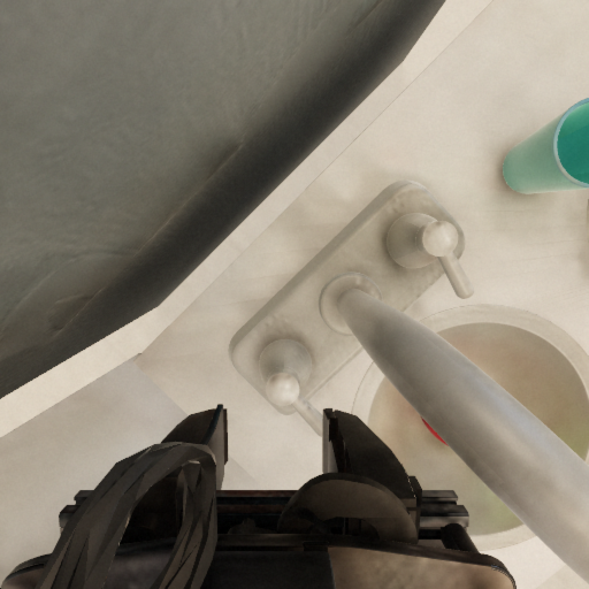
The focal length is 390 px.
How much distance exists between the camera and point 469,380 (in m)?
0.090

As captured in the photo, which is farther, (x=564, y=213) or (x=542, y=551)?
(x=542, y=551)

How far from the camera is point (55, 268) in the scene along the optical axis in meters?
0.194

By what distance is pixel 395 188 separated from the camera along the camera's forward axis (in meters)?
0.220

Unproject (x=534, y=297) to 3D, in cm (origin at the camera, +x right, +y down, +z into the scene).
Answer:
(14.6, 0.2, 23.6)

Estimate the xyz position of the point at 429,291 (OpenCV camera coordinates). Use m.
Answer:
(0.082, -0.002, 0.236)

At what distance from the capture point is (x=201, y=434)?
119 millimetres

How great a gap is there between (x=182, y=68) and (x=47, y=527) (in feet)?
0.534

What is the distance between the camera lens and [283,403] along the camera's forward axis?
0.183m

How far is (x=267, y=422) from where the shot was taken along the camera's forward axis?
9.71 inches

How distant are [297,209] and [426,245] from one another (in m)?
0.086

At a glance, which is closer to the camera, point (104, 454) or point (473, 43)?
point (104, 454)

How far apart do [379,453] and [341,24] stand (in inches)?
9.91

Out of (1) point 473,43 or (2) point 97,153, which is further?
(1) point 473,43

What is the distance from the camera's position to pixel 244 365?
228mm

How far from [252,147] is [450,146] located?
6.24 inches

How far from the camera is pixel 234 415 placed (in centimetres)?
24.6
